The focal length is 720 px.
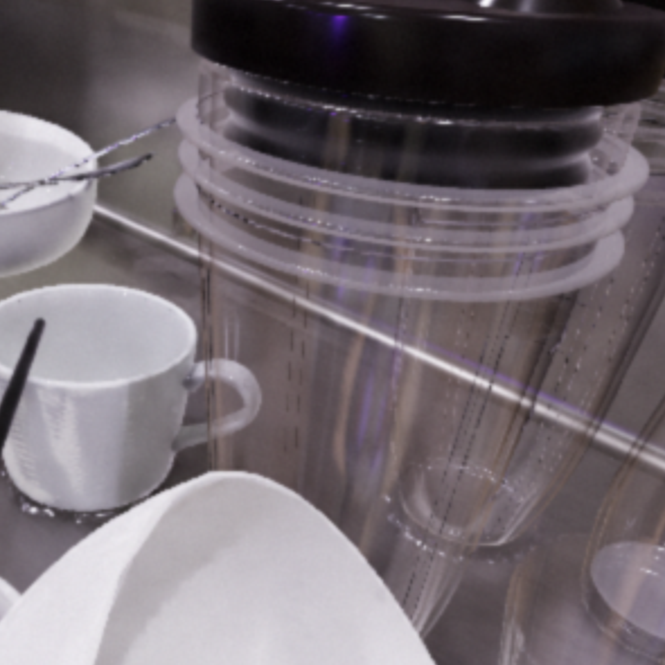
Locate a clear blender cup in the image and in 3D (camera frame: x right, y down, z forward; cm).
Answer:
[418, 337], at (1.6, 0.2, 14.6)

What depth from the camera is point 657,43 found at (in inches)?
5.36

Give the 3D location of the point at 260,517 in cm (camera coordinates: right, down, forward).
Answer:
(-1.7, 4.3, 15.9)

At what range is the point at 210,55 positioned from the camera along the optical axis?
14.0 cm

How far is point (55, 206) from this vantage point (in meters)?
0.41

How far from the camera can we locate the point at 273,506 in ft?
0.51

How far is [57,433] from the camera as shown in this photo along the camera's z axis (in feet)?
0.85

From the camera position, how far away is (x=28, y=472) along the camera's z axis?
0.28 m

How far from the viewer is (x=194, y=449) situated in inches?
13.41

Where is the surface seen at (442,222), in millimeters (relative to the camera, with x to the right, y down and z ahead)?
(19, -18, 133)

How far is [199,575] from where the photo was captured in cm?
16.3
